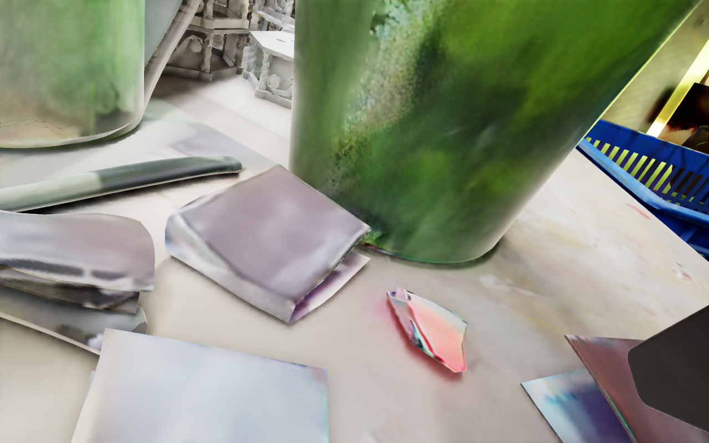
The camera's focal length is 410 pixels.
The z-distance from the camera to the cutting pliers at pixel (163, 171) is 16.5cm.
The z-distance from the camera to pixel (366, 303) is 14.2cm.
The depth of the folded mauve square at pixel (258, 220) is 13.5cm.
For the small mauve square at pixel (112, 273) versus pixel (212, 206), closer to the camera is the small mauve square at pixel (112, 273).
The z-distance from the camera to pixel (679, 423) is 11.4cm.
In this image, the depth of pixel (333, 378) is roughly 11.2cm.
Of the pink scrap at pixel (436, 325) and pixel (170, 91), the camera is farther from pixel (170, 91).
